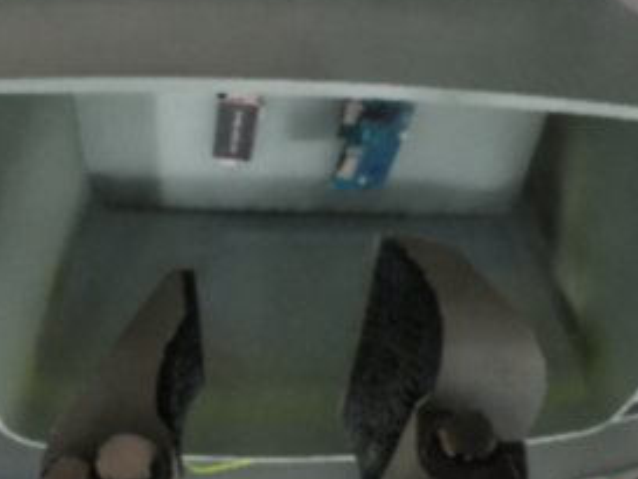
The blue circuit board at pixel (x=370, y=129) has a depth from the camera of 17.1 cm.
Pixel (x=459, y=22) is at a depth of 8.8 cm.
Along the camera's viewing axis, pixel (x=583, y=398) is 15.3 cm out.
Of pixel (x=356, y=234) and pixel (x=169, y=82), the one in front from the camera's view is pixel (x=169, y=82).
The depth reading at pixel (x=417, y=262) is 8.5 cm.
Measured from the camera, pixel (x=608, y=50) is 8.9 cm away.
